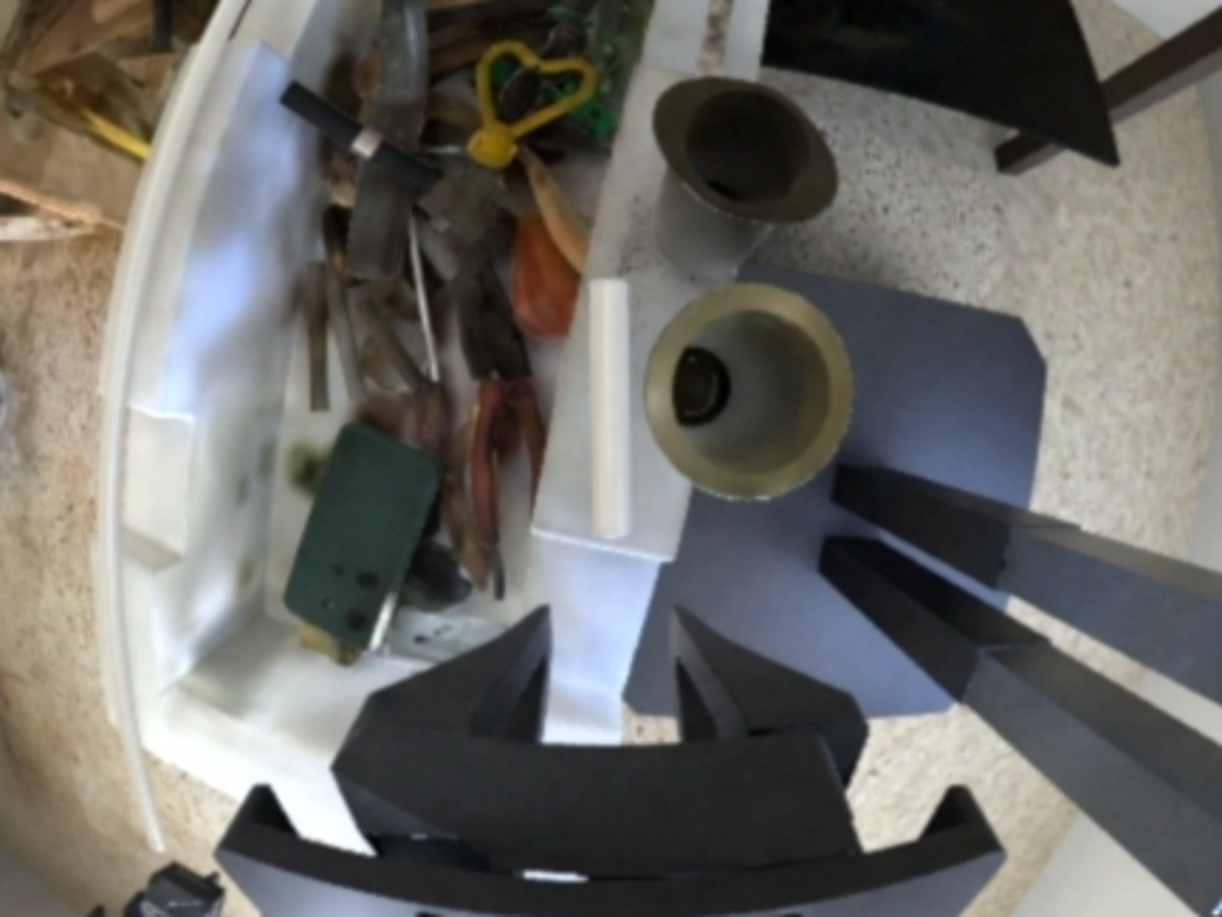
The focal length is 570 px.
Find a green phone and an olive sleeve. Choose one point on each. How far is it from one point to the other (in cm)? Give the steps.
Green phone: pixel (345, 560), depth ≈ 36.1 cm
Olive sleeve: pixel (802, 359), depth ≈ 15.0 cm
Offset in the image plane ≈ 27.5 cm
Depth offset = 36.1 - 15.0 = 21.1 cm
Straight-line distance = √(offset in the image plane² + depth offset²) = √(27.5² + 21.1²) = 34.7 cm
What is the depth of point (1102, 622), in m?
0.218
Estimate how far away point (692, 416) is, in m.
0.251
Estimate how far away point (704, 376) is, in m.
0.256
